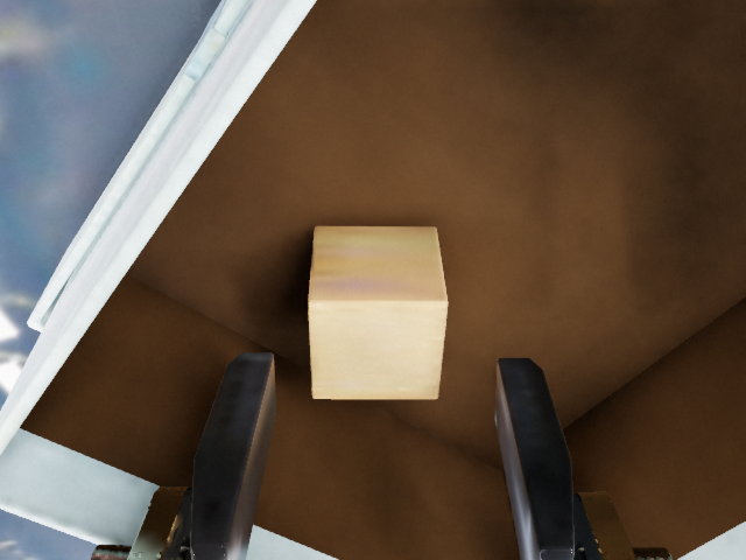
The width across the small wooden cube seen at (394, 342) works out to 1.1 in.
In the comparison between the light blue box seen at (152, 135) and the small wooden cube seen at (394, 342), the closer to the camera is the light blue box.
